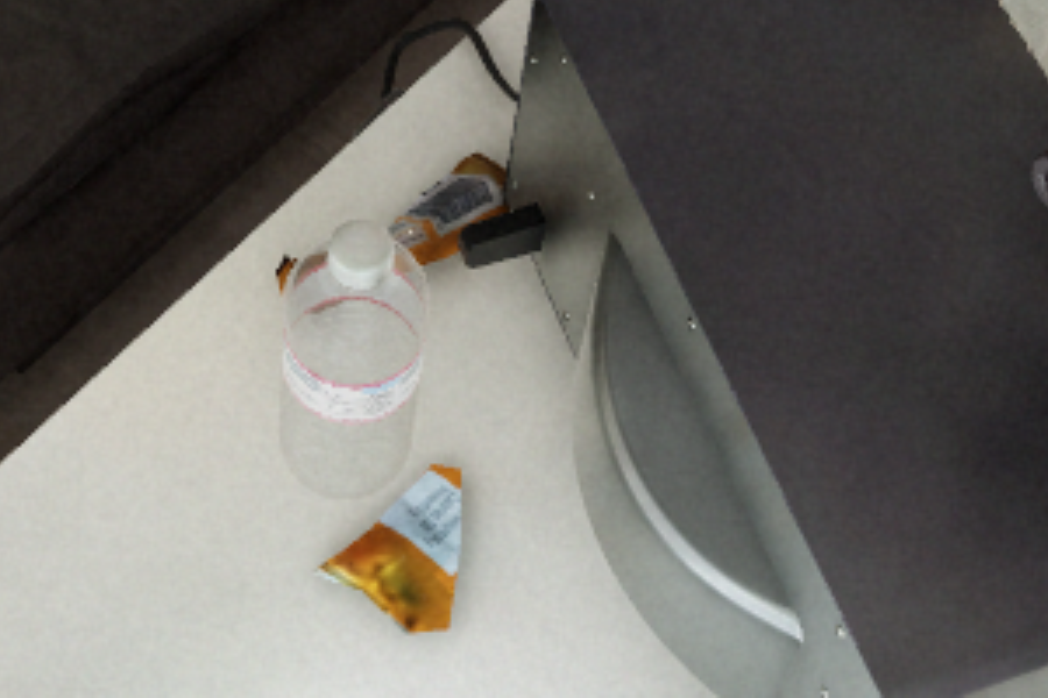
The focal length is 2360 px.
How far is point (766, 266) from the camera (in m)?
0.983
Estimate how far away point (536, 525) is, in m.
1.131
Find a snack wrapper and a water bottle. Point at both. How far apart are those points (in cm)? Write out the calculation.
Snack wrapper: pixel (424, 574), depth ≈ 109.8 cm
Water bottle: pixel (365, 434), depth ≈ 106.4 cm
Offset across the image ≈ 7.5 cm
Depth offset = 109.8 − 106.4 = 3.4 cm
Straight-line distance = √(offset across the image² + depth offset²) = √(7.5² + 3.4²) = 8.2 cm
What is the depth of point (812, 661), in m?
0.944
